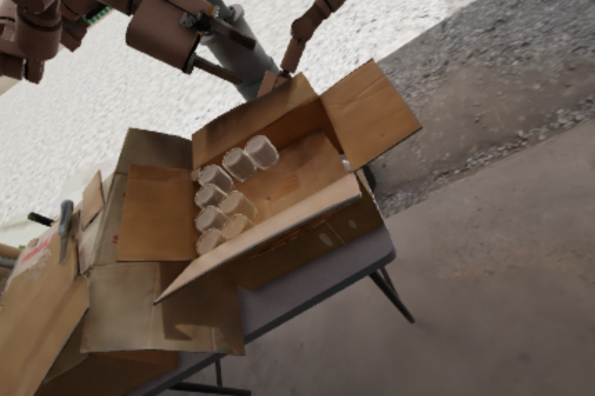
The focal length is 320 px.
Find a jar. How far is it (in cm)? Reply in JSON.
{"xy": [245, 170], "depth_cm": 76.0}
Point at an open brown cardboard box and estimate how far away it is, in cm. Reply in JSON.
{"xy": [163, 224], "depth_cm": 65.6}
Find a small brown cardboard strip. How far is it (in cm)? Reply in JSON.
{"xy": [90, 196], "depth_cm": 82.9}
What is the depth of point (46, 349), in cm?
59.4
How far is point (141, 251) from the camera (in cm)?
59.8
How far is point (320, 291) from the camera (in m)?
0.705
